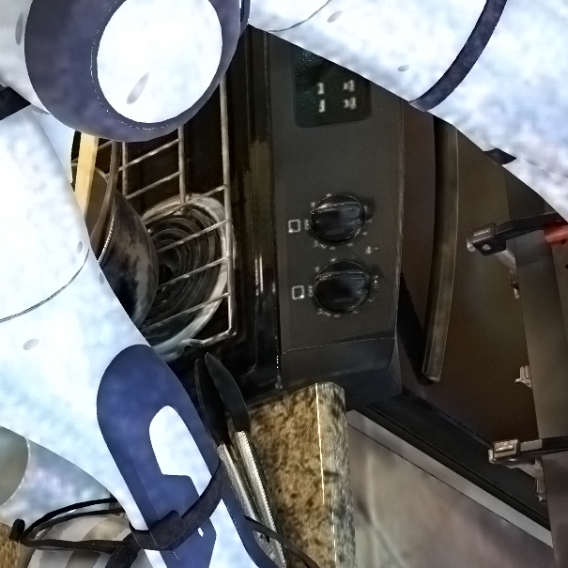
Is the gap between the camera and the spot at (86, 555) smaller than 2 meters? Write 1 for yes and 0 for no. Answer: 1
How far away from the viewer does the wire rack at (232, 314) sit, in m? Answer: 1.49 meters
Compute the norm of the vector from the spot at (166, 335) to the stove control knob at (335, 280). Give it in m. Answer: 0.23 meters
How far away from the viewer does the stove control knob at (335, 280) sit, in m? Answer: 1.45 meters
